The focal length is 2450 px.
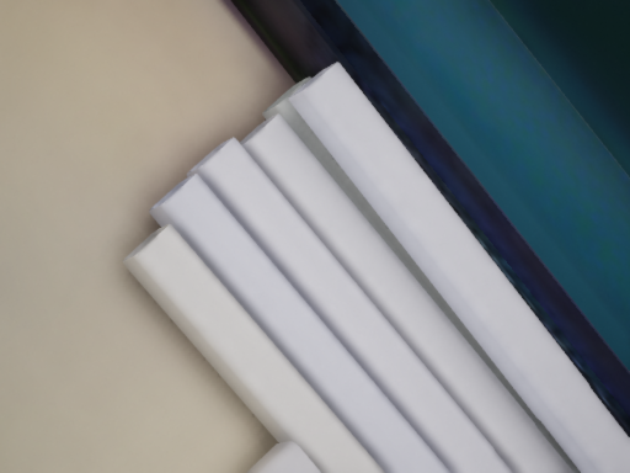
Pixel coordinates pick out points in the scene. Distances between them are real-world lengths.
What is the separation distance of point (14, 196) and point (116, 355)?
6.3 centimetres

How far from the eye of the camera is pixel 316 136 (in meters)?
0.840

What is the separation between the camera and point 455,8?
0.921m

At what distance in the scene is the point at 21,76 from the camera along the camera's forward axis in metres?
0.828

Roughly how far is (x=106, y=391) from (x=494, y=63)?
0.677ft

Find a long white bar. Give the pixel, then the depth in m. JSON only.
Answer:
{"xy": [282, 400], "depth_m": 0.824}

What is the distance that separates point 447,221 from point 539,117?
4.25 inches

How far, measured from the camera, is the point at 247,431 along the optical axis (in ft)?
2.753

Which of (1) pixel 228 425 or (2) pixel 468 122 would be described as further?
(2) pixel 468 122

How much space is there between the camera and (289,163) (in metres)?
0.838

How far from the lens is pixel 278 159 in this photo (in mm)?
837

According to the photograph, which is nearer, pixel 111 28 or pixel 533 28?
pixel 111 28

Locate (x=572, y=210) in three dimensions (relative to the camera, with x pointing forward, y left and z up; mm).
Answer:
(926, -97, 10)

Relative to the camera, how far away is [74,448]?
81.6 cm

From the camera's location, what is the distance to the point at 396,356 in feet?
2.762

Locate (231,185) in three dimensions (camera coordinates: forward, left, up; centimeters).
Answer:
(82.9, 2.8, 1.7)

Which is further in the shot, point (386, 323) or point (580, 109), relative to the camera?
point (580, 109)

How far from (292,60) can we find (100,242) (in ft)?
0.318
